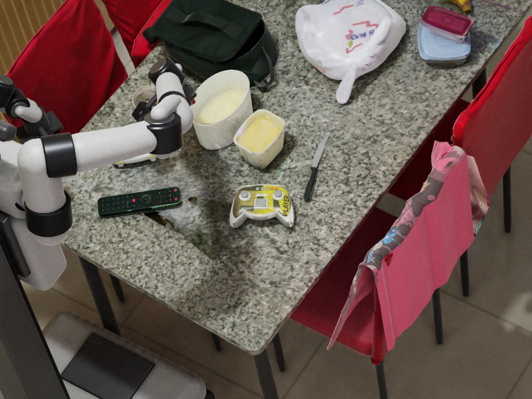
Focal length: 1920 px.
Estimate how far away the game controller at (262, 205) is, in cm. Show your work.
True span ≈ 14.0 cm
Edges: (231, 206), (292, 205)
Apparent span = sqrt((292 - 231)^2 + (206 - 205)^2) = 61 px
Distance = focal length * true span / apparent span = 1920 * 14.0 / 61 = 440.7 cm
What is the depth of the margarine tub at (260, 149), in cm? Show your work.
True span ≈ 12.7 cm
Edges: (244, 157), (279, 116)
Apparent span = sqrt((279 - 244)^2 + (157 - 116)^2) = 54 px
Distance = focal length * true span / apparent span = 1920 * 12.7 / 54 = 451.6 cm
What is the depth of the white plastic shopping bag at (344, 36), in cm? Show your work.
True span ≈ 22.6 cm
Edges: (310, 4), (377, 66)
Apparent span = sqrt((377 - 310)^2 + (66 - 4)^2) = 91 px
Distance = focal length * true span / apparent span = 1920 * 22.6 / 91 = 476.8 cm
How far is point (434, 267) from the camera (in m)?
4.377
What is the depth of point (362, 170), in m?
4.480
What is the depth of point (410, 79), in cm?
461.4
